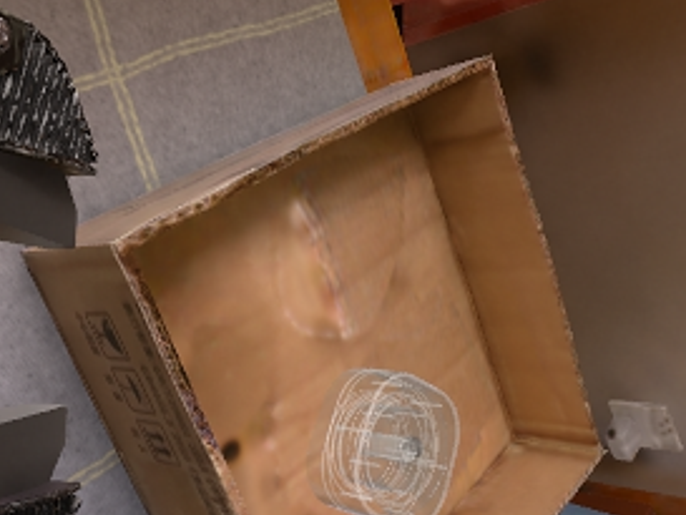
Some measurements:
1. camera distance: point [551, 410] less than the clear plastic container at pixel [390, 471]?
no
2. Estimate, in the real 3D scene, the distance from the clear plastic container at pixel [390, 471] to point [488, 232]. I need it in m. Number only.
0.157
3. How much distance separates the camera from point [486, 162], in m? Number only.
0.461
4. The brown cardboard box at pixel [267, 305] and point [458, 207]: how much farther off is the second one, in m? Number only.
0.093
